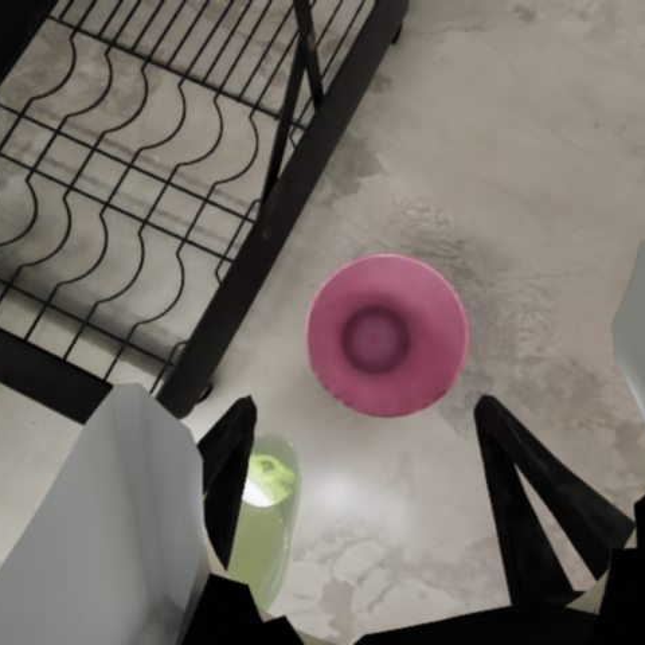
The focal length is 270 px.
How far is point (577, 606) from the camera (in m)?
0.017
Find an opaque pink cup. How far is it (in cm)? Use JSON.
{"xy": [395, 327], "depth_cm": 23.2}
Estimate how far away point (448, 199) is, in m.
0.246
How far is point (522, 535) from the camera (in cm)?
9.1
